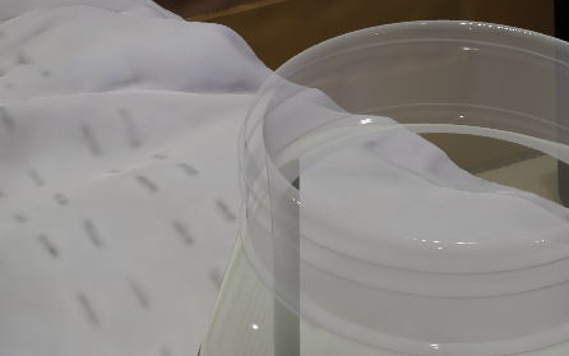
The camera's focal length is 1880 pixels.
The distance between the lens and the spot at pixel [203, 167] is 48 centimetres.
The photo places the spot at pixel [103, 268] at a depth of 46 centimetres.
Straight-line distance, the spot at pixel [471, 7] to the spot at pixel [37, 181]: 158 centimetres.
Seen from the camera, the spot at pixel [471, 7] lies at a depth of 205 centimetres.
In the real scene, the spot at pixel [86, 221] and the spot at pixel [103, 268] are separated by 2 centimetres, point to point.
